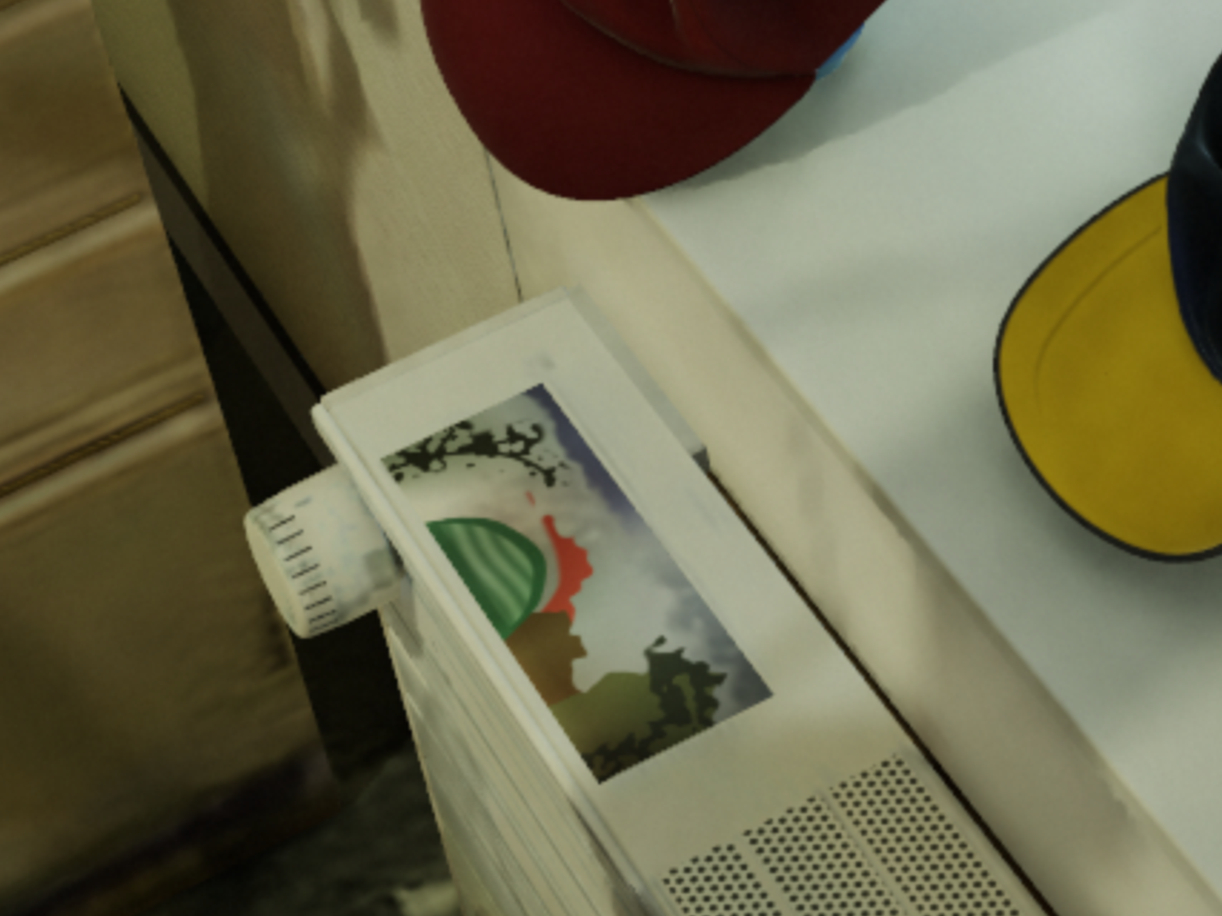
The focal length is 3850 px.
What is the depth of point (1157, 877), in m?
1.265
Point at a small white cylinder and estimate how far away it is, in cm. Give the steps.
Position in the image: (296, 530)
Edges: (292, 487), (357, 617)
Size in the image = √((357 - 292)² + (617 - 487)²) = 145 px
Real size ≈ 6.1 cm
Depth = focal length · real size / size in the image = 3850 · 6.1 / 145 = 162.0 cm
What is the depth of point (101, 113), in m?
1.910
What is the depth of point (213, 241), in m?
2.510
